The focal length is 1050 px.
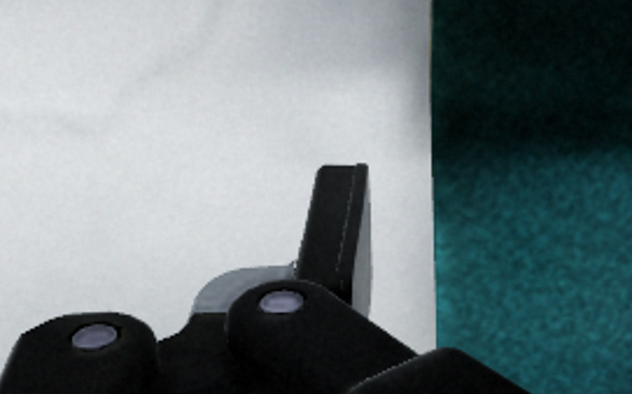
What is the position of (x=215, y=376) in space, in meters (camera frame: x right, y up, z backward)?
(-0.010, -0.019, -0.112)

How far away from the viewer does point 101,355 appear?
107mm

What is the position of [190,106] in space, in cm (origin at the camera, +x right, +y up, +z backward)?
(-2.1, 1.5, -18.0)

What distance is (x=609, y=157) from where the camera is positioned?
0.508 ft

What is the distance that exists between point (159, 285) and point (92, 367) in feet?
0.302

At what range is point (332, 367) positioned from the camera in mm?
102

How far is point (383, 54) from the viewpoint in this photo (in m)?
0.172

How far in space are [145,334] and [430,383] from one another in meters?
0.033

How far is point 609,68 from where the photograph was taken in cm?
14.8

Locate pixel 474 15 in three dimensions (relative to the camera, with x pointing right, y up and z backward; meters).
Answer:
(0.022, 0.026, -0.147)

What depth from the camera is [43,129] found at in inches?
7.27

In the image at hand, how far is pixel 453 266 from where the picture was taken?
0.543ft

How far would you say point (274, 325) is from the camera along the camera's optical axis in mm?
109

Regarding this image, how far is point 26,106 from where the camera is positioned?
0.183 metres

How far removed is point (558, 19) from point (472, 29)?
12 millimetres
